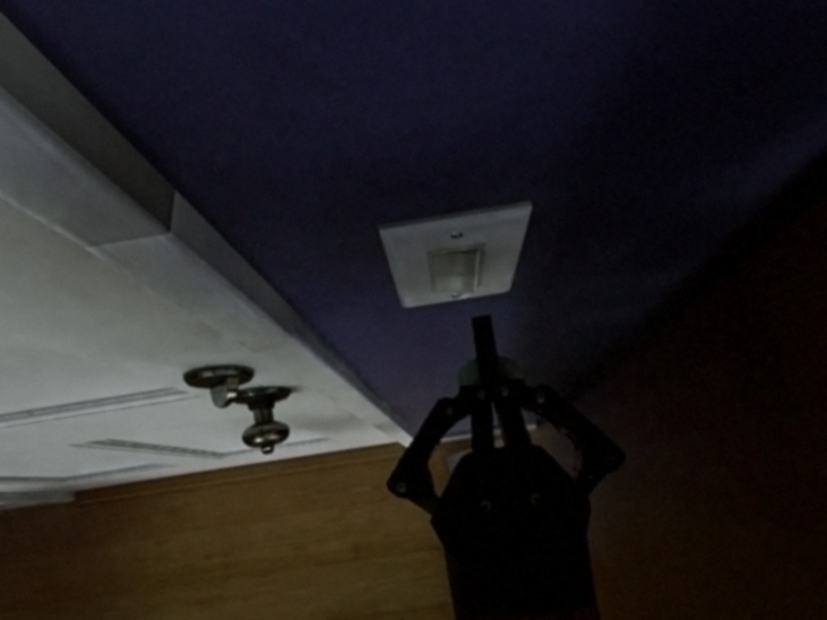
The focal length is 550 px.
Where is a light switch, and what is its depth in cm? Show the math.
Location: (408, 259)
Endpoints: (390, 266), (521, 245)
Size in the image = √((521 − 390)² + (266 − 245)²) = 133 px
Real size ≈ 7.7 cm
Depth = focal length × real size ÷ size in the image = 550 × 7.7 ÷ 133 = 31.8 cm
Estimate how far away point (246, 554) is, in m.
1.469
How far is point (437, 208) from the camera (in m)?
0.277
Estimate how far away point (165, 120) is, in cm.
19.0
